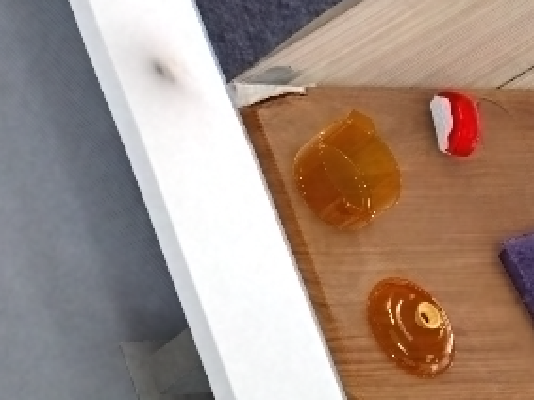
Prompt: In the real world, how wide is the transparent orange lid near column 408, row 310?
Response: 0.09 meters

